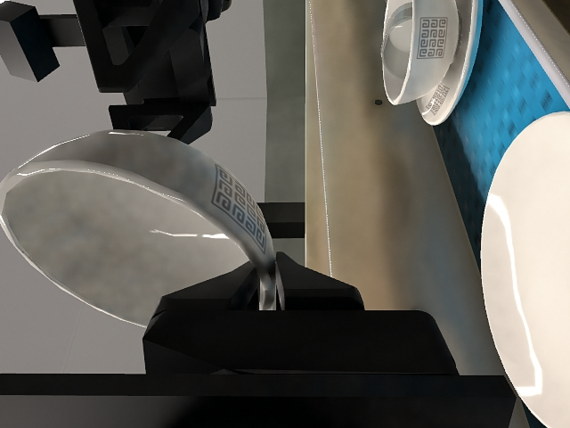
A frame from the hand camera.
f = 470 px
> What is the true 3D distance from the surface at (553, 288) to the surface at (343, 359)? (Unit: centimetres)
20.4
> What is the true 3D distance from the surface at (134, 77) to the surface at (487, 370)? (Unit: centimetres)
28.7
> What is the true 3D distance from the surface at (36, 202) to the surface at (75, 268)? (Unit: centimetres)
4.1
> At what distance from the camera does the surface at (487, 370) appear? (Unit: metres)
0.317
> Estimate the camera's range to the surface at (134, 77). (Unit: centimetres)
22.3
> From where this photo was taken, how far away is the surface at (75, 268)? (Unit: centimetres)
22.2
